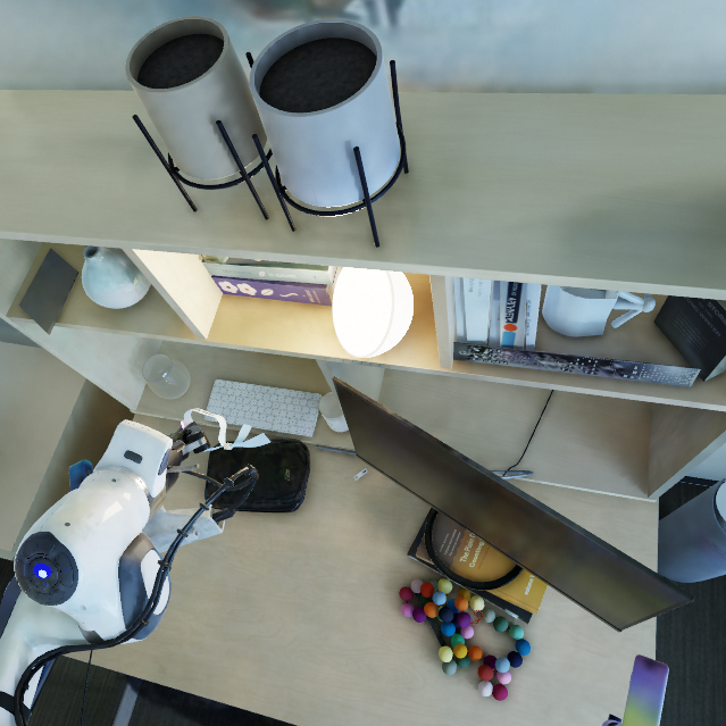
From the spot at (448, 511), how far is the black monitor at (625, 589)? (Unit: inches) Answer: 13.0 inches
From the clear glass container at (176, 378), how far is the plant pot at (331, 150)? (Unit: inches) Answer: 38.4 inches
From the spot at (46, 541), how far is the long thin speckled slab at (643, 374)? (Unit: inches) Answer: 28.8 inches
